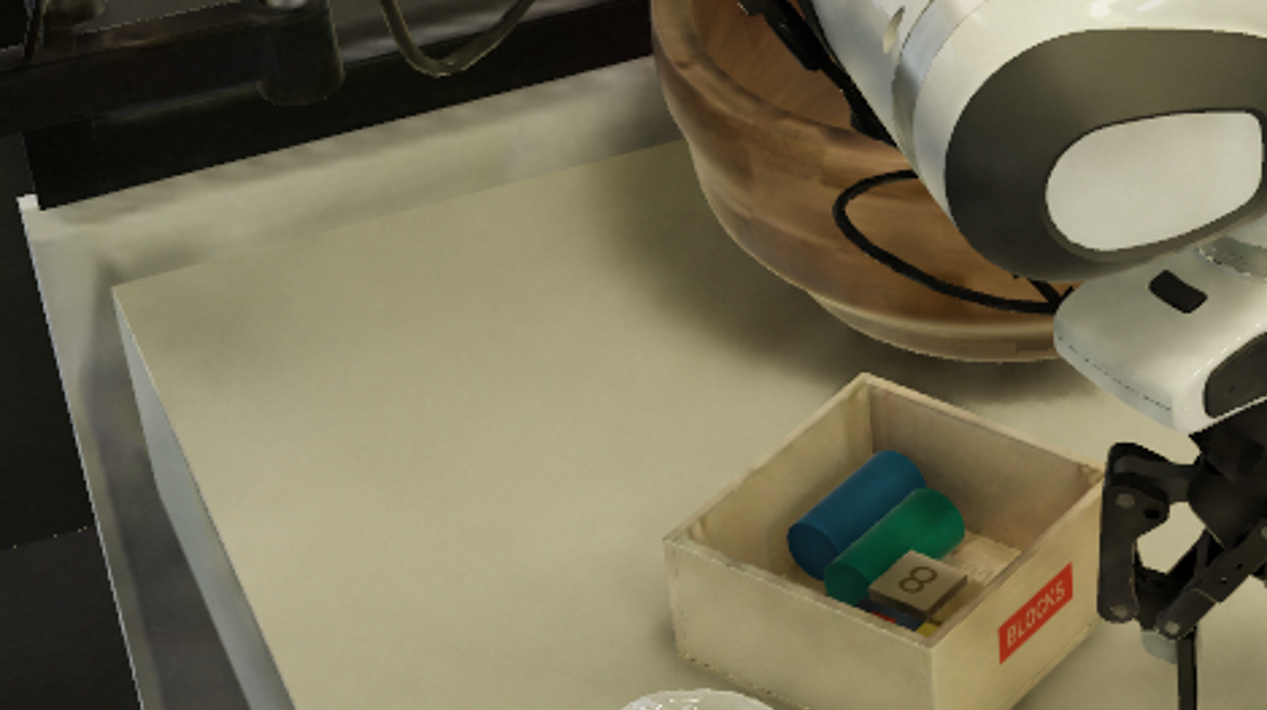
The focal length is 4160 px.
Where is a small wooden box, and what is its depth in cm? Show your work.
Position in the image: (1041, 608)
Endpoints: (723, 488), (1077, 642)
Size in the image = √((1077 - 723)² + (642 - 488)²) = 386 px
Physical size ≈ 15.5 cm
Distance = focal length × physical size / size in the image = 4160 × 15.5 / 386 = 167.0 cm
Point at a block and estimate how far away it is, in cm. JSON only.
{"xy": [919, 600], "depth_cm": 165.2}
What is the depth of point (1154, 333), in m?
1.31
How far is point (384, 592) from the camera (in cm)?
172.7
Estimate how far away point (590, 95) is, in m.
2.00
